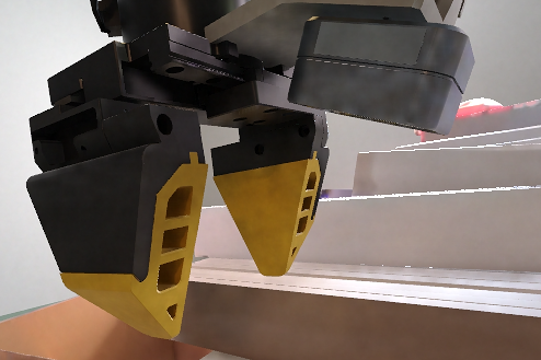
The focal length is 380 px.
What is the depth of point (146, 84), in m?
0.128
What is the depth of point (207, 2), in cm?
13.6
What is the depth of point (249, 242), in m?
0.203
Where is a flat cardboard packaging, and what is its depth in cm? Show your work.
Location: (462, 218)
Edge pixels: (424, 266), (427, 194)
Span in pixels = sqrt((427 - 424)^2 + (266 - 194)^2) = 72 px
Physical span: about 5.5 cm
Distance from the camera = focal length * physical span / span in pixels = 380 * 5.5 / 72 = 29.0 cm
